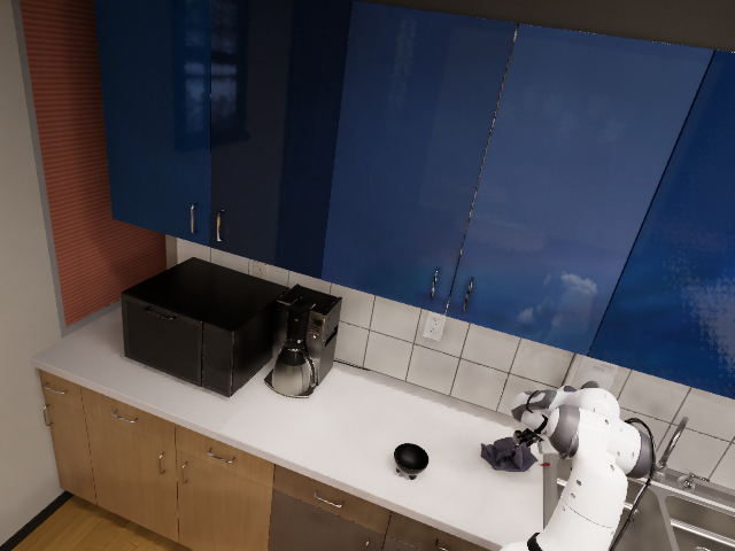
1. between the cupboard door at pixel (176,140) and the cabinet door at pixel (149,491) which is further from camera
the cabinet door
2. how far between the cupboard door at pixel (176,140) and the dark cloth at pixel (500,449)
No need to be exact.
approx. 1.6 meters
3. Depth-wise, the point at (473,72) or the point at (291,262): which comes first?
the point at (473,72)
